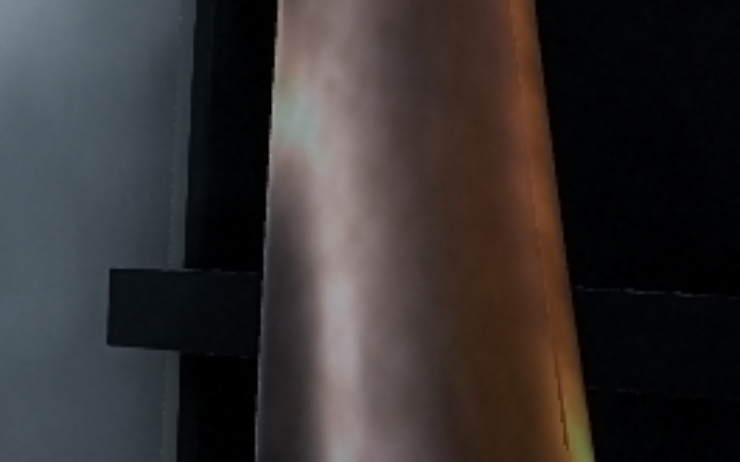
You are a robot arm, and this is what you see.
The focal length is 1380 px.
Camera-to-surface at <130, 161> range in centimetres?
The surface at <130, 161> is at a depth of 21.1 centimetres.

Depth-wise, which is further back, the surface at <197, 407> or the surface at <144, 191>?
Between the surface at <197, 407> and the surface at <144, 191>, the greater distance from the camera belongs to the surface at <144, 191>.

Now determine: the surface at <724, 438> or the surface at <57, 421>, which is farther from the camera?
Between the surface at <724, 438> and the surface at <57, 421>, the more distant from the lens is the surface at <57, 421>.

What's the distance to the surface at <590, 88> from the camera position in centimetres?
Looking through the camera, the surface at <590, 88> is about 19.2 centimetres away.

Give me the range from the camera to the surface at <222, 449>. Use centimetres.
The range from the camera to the surface at <222, 449> is 17.7 centimetres.

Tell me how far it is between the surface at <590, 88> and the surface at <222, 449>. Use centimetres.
The distance of the surface at <590, 88> from the surface at <222, 449> is about 7.0 centimetres.

